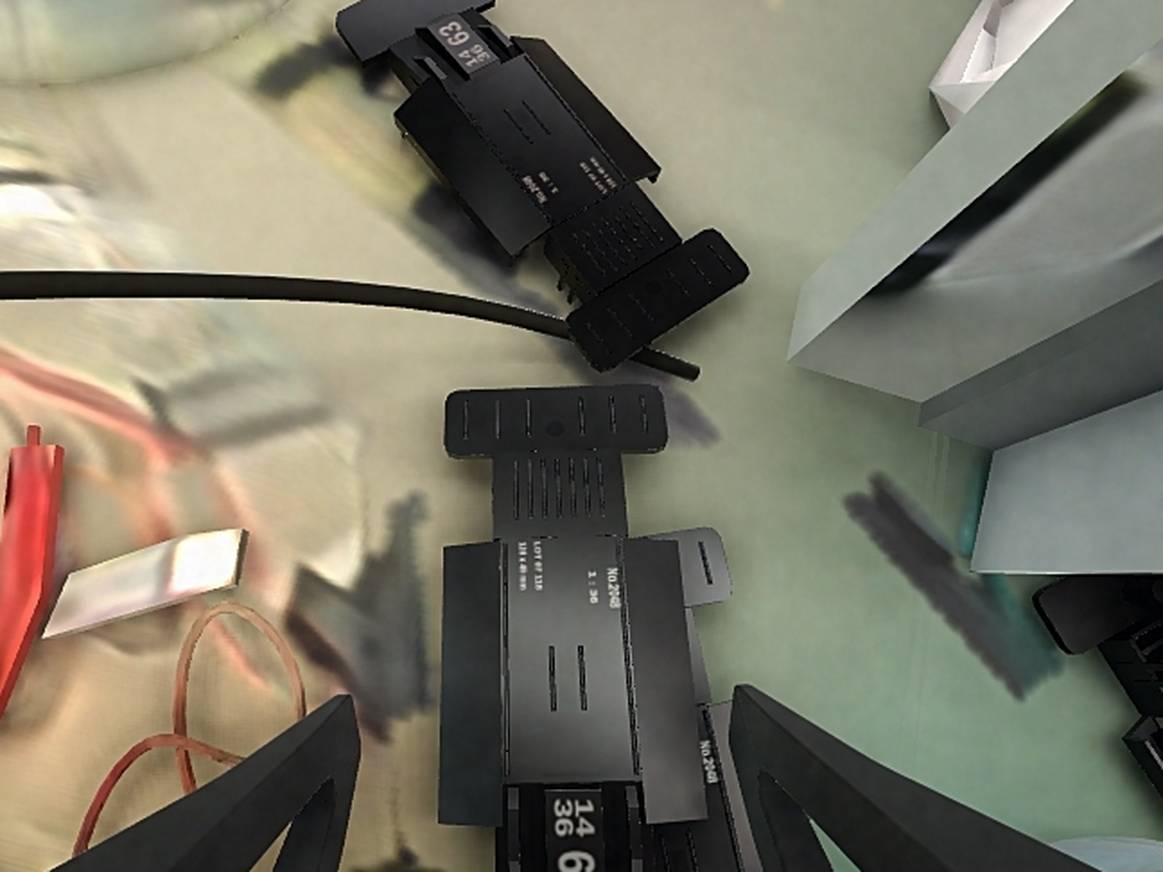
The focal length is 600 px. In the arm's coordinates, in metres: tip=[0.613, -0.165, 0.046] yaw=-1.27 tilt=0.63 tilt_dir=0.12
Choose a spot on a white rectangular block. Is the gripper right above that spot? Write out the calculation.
White rectangular block: at (214, 571)
Going straight down, the gripper lands at: (529, 704)
Gap right in the picture ≈ -0.069 m
Gap up in the picture ≈ 0.031 m
Picture right, in the arm's axes = (cos(yaw), sin(yaw)) = (cos(-1.27), sin(-1.27)) = (0.296, -0.955)
Picture up, in the arm's axes = (-sin(yaw), cos(yaw)) = (0.955, 0.296)
Move = gap right × picture right + gap up × picture up = -0.069 × (0.296, -0.955) + 0.031 × (0.955, 0.296) = (0.009, 0.075) m
Goal = tip + move = (0.613, -0.165) + (0.009, 0.075) = (0.622, -0.090) m
Length of the move = √(0.009² + 0.075²) = 0.076 m
Lined up (within 0.02 m)? 0.076 ≥ 0.02, so no
